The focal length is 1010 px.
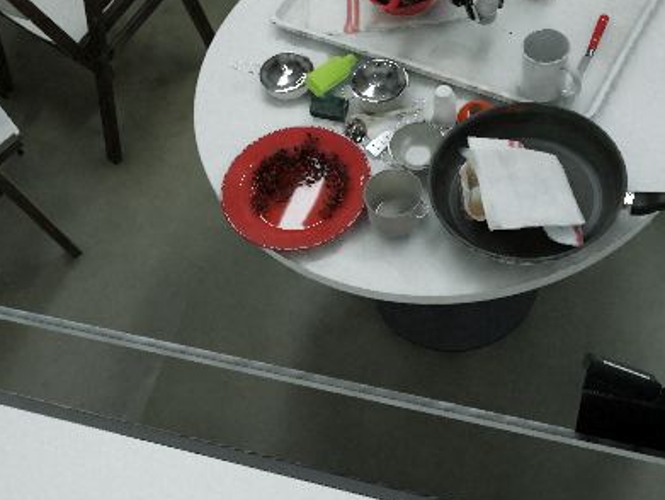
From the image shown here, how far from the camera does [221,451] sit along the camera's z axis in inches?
87.02

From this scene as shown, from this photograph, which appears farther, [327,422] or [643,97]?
[327,422]

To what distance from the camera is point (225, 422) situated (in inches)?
91.35

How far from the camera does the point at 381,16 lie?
191.6 cm

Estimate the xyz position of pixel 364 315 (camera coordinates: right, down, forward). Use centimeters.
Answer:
(7.6, 15.6, 241.9)

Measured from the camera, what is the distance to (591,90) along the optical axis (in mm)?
1761

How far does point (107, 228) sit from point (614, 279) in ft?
4.212

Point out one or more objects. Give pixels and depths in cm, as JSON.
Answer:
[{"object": "white napkin", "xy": [534, 181], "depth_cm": 159.8}, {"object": "red plate", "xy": [283, 221], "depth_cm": 170.6}]

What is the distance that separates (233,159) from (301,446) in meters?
0.770

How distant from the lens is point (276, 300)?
97.40 inches

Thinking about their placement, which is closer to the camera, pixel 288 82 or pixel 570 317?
pixel 288 82

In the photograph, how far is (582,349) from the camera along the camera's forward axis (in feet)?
7.551

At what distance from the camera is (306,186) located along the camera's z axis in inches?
68.38

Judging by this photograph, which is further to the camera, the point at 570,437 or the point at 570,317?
the point at 570,317

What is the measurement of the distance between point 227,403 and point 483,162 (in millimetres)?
1034

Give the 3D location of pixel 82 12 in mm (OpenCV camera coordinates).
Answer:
(-645, -612, 2580)

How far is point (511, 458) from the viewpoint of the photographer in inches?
86.25

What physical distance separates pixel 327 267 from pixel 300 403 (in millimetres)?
748
